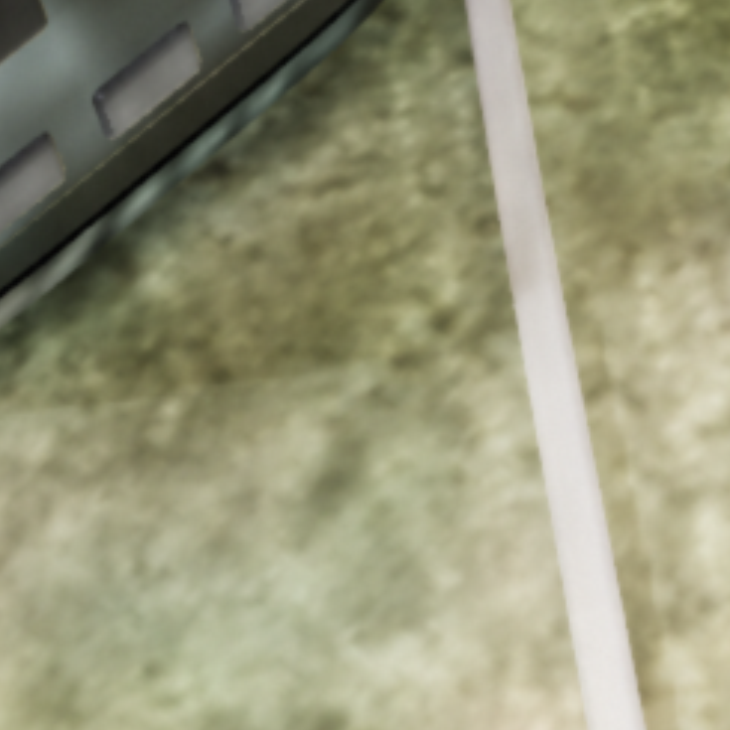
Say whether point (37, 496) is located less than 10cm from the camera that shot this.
No
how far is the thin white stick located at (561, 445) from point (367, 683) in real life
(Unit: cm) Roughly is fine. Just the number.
4
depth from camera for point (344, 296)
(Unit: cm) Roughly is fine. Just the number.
31
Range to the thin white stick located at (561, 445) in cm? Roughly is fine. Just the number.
28
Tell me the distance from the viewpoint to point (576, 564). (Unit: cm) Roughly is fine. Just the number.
27
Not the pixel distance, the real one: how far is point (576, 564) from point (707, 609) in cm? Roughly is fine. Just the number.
2
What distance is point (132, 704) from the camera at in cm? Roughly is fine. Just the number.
27
